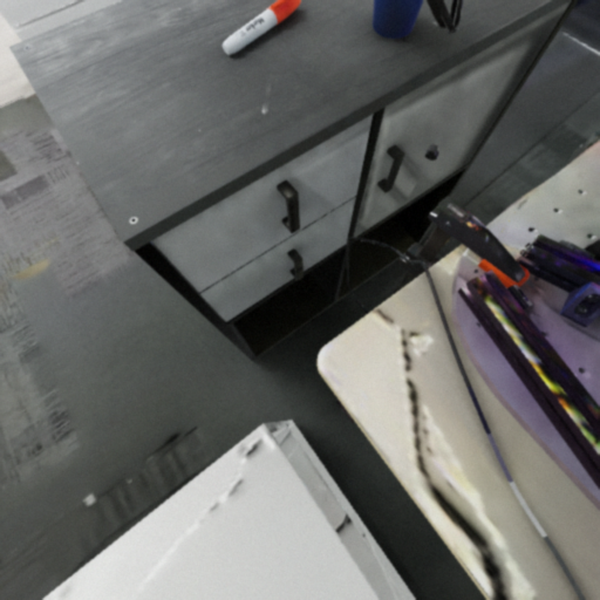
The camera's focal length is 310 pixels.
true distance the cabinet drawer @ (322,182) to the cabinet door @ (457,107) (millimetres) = 283
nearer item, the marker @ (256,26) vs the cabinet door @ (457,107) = marker
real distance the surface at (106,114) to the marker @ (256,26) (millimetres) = 226
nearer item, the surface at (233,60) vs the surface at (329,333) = surface at (233,60)
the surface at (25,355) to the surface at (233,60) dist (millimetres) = 1186
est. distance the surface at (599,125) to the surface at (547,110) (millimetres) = 218
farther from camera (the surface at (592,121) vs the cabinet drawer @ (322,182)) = surface at (592,121)
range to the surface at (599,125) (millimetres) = 1349
